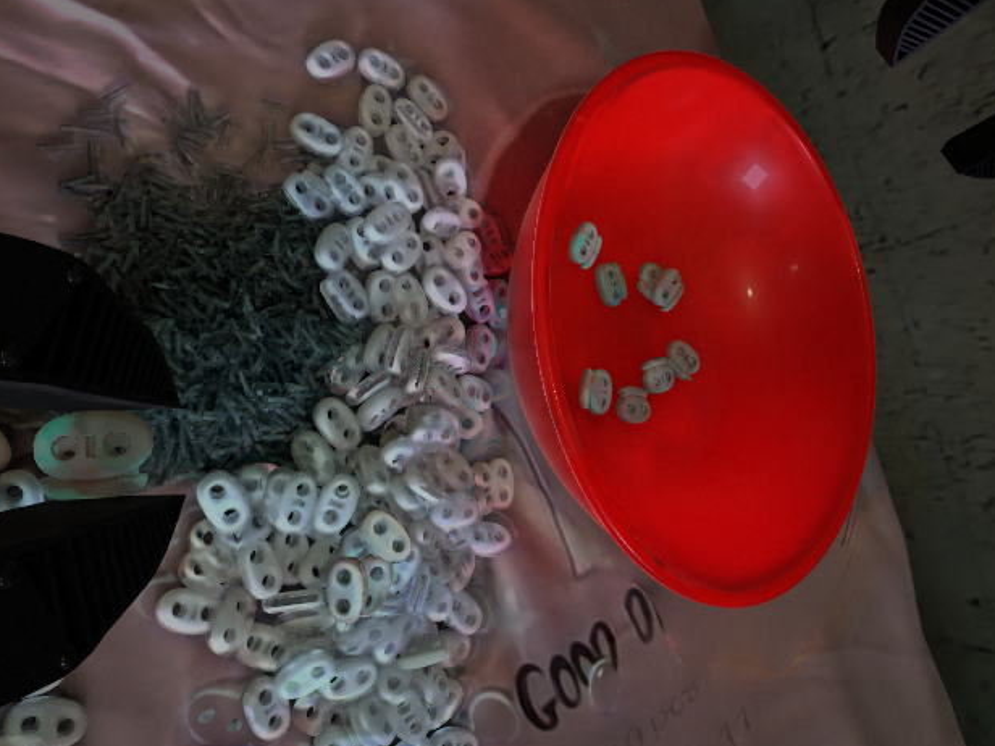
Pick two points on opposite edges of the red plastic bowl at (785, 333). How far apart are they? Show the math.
True size ≈ 24.9 cm
Edge pixels: (691, 52), (691, 600)
Size in the image = 600 - 52 = 548 px
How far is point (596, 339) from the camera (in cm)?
42.1
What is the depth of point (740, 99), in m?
0.420
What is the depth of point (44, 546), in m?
0.128
